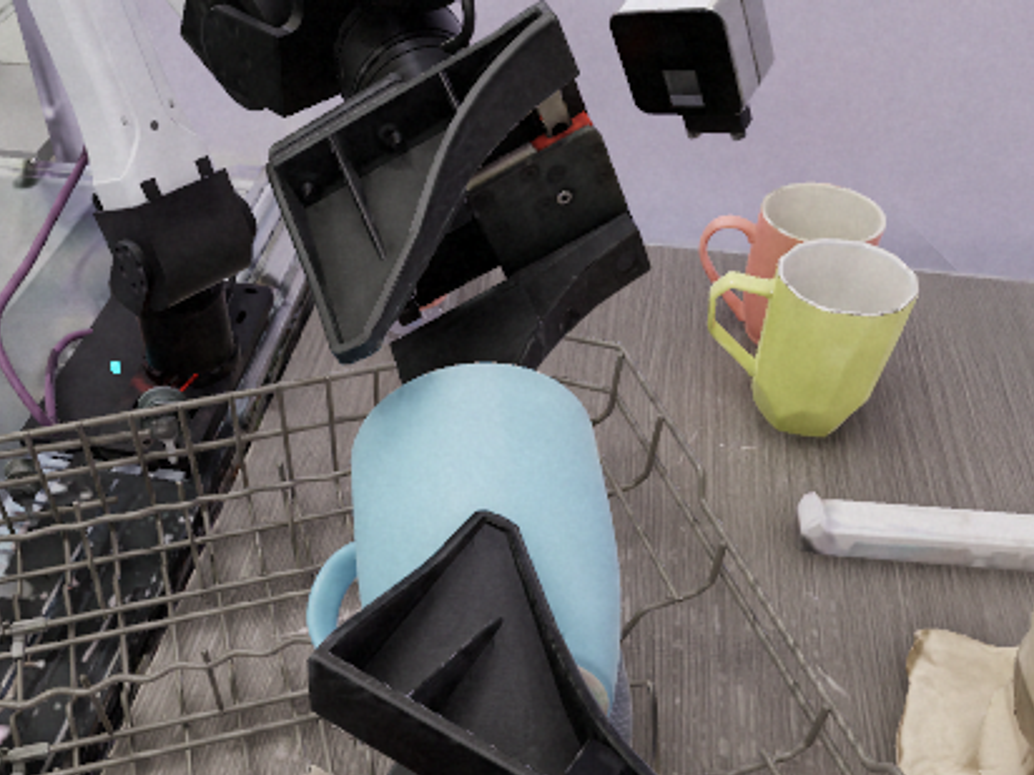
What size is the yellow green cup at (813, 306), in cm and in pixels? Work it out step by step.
Physical size ≈ 10.7 cm
Edge pixels: (781, 256), (870, 394)
Size in the image = √((870 - 781)² + (394 - 256)²) = 164 px
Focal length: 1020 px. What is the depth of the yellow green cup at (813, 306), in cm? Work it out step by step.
Distance from the camera = focal length × physical size / size in the image = 1020 × 10.7 / 164 = 66.5 cm
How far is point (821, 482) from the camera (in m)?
0.673
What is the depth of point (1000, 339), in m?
0.773
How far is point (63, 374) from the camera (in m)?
0.748
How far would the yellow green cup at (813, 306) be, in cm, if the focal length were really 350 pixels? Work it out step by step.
Distance from the camera = focal length × physical size / size in the image = 350 × 10.7 / 164 = 22.8 cm
